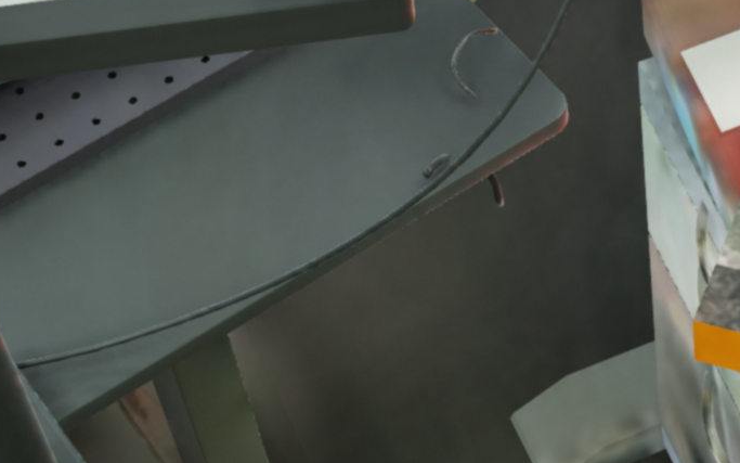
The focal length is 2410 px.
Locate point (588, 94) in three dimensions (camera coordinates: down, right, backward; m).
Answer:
(-0.134, 0.215, -2.367)

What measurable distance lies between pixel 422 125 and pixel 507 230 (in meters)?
0.874

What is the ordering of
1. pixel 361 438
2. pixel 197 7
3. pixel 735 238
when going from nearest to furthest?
pixel 197 7
pixel 735 238
pixel 361 438

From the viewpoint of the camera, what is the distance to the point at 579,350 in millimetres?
2184

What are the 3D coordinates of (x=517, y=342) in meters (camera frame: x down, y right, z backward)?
(0.101, 0.135, -2.199)

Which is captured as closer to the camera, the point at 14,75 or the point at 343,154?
the point at 14,75

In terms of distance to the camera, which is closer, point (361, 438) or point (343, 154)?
point (343, 154)

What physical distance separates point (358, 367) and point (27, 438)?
1.006 metres

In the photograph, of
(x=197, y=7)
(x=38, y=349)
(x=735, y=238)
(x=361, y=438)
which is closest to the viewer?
(x=197, y=7)

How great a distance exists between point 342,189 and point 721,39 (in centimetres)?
36.8

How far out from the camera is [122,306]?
1362 mm

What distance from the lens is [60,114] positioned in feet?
4.717

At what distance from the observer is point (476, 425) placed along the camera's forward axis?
215.0 centimetres

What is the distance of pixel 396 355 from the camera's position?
2.208 meters

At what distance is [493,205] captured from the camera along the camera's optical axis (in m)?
2.298

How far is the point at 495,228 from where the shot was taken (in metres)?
2.282

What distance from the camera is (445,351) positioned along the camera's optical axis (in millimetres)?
2203

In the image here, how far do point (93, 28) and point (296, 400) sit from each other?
123.3cm

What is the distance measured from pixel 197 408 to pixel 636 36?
75.9 cm

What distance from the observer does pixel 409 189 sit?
138.5 cm

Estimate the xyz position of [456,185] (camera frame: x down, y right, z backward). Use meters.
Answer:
(-0.026, 0.050, -1.389)

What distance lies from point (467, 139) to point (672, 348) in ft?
1.868

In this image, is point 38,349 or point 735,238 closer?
point 38,349
